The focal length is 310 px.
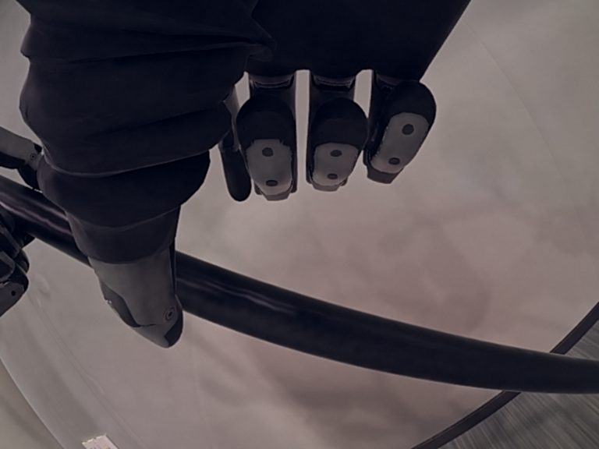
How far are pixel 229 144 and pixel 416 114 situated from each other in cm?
7.7

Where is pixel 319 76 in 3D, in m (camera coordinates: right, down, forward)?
(0.005, -0.041, 0.078)

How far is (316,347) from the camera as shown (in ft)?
0.341

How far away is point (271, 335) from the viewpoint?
0.104 m

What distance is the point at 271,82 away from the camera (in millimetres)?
80

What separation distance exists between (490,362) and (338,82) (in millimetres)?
120

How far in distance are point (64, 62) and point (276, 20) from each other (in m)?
0.039

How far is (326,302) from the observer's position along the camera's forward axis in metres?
0.112

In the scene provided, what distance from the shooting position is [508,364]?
0.103 m

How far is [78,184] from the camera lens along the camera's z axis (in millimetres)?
27

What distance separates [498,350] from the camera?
0.107m

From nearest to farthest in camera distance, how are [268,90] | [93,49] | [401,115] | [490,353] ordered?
[93,49]
[401,115]
[268,90]
[490,353]

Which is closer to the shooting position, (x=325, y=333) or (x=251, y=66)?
(x=251, y=66)

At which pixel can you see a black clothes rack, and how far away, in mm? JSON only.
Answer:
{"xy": [382, 351], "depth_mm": 103}

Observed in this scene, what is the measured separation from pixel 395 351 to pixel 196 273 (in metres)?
0.077

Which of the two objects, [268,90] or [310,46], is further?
[268,90]

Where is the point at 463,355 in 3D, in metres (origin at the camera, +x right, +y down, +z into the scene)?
(0.065, 0.052, 0.103)

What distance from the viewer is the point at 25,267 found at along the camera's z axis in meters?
0.102
